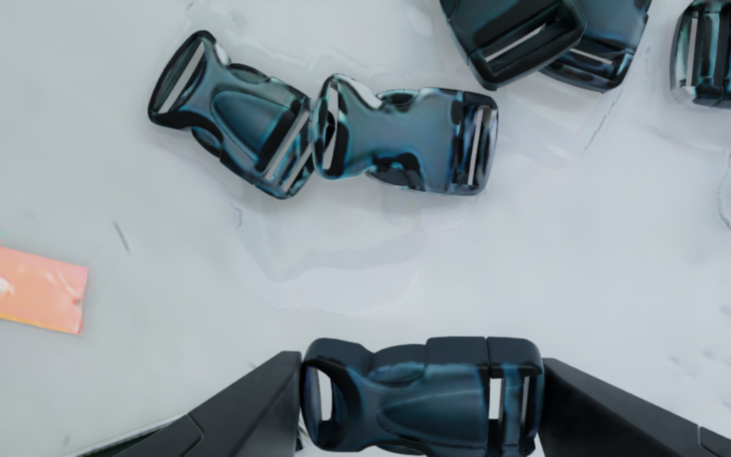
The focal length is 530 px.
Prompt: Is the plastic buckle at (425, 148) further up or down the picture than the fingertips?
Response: up

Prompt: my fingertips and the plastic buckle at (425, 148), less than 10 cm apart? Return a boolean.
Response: true

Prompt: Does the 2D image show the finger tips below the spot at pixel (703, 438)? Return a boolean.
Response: false

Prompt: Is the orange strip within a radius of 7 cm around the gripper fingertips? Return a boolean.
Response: false

